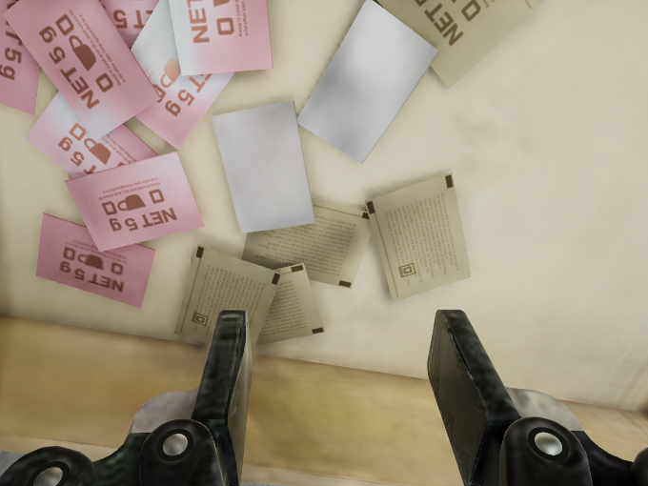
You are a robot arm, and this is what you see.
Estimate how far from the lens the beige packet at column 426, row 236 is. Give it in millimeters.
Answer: 235 millimeters
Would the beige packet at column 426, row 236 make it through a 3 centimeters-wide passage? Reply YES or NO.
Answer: NO
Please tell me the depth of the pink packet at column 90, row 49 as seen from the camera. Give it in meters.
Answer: 0.191 meters
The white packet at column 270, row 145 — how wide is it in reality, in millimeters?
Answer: 39 millimeters
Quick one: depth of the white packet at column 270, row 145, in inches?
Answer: 8.3 inches
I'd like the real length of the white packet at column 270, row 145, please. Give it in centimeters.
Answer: 5.7 centimeters
